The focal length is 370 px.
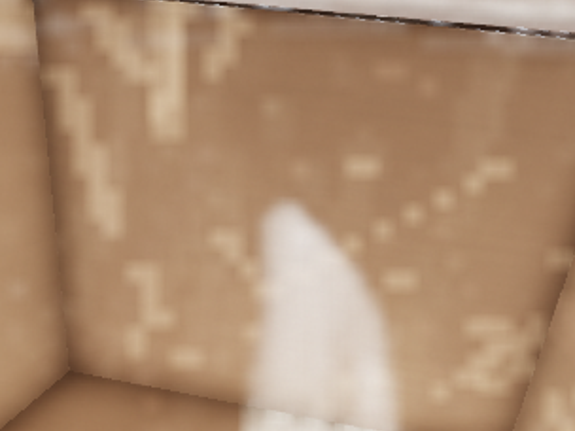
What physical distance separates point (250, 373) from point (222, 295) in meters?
0.020

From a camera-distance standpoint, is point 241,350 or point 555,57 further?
point 241,350

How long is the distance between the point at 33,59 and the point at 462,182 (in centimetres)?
8.4

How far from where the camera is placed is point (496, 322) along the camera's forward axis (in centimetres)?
7.1

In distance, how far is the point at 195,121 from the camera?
73 mm

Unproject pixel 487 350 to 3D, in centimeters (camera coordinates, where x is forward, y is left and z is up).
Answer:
(7.2, -4.1, -2.8)

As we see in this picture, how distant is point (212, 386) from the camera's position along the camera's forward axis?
3.42 inches

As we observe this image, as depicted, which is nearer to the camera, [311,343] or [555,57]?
[555,57]

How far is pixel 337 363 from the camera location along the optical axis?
0.260 ft

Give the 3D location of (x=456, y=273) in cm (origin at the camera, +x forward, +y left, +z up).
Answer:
(7.0, -3.3, -1.2)

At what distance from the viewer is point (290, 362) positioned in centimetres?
8.1

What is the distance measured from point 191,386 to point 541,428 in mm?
75

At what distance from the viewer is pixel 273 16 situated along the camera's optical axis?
2.60 inches

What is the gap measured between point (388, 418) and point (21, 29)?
107 mm

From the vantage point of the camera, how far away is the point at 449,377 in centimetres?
7.5

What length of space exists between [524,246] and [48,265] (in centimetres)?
9.8

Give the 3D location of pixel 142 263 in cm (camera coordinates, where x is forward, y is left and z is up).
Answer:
(8.2, 3.1, -1.1)

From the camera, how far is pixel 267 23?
0.066m

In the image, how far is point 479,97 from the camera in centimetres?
6.2
